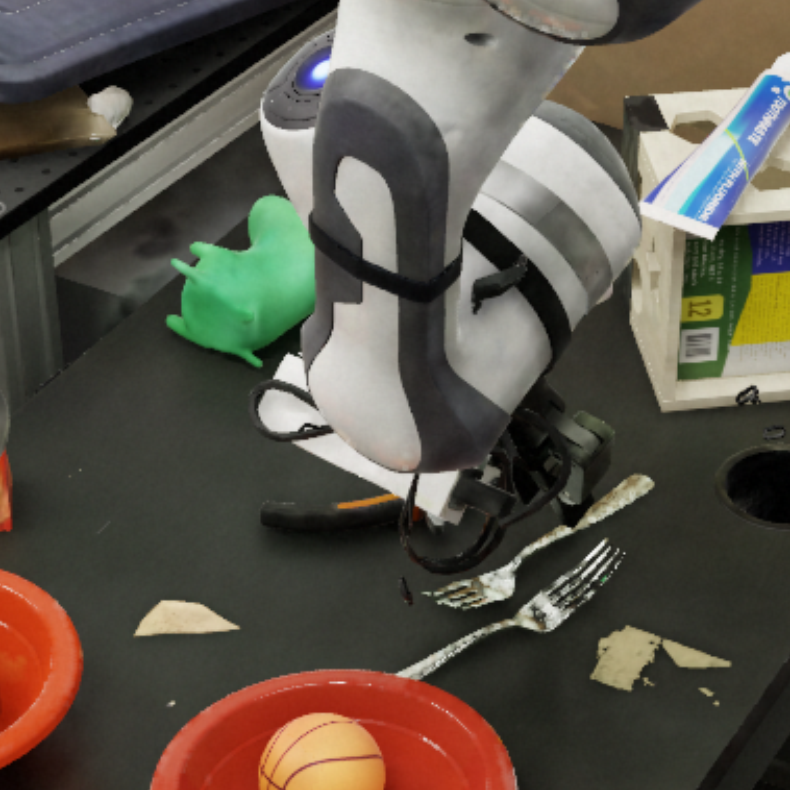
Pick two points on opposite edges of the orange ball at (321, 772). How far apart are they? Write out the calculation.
Physical size: about 6.1 cm
Opposite edges: (260, 758), (383, 786)
Size in the image = sqrt((383 - 260)^2 + (786 - 758)^2) = 126 px
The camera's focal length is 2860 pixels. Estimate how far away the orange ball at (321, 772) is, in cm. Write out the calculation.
Distance from the camera = focal length * physical size / size in the image = 2860 * 6.1 / 126 = 138.5 cm
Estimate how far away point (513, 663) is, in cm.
154.1
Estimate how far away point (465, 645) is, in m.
1.538
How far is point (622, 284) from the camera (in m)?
1.821
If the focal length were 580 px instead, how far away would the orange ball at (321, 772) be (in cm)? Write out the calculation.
Distance from the camera = focal length * physical size / size in the image = 580 * 6.1 / 126 = 28.1 cm
